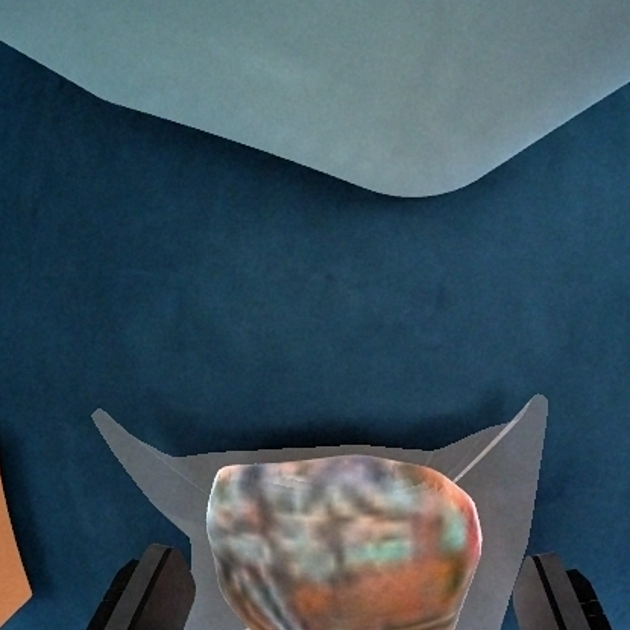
fingers to pixel (529, 319) forward along the gripper's pointing direction (inches) = 1.2
fingertip-to-pixel (293, 383) distance (inches) = 2.0
end effector lateral offset to pixel (529, 319) (inches; use signs: + is right) = +1.8
vertical error from the gripper axis to pixel (529, 319), wrist view (inches; count down as positive) = -2.2
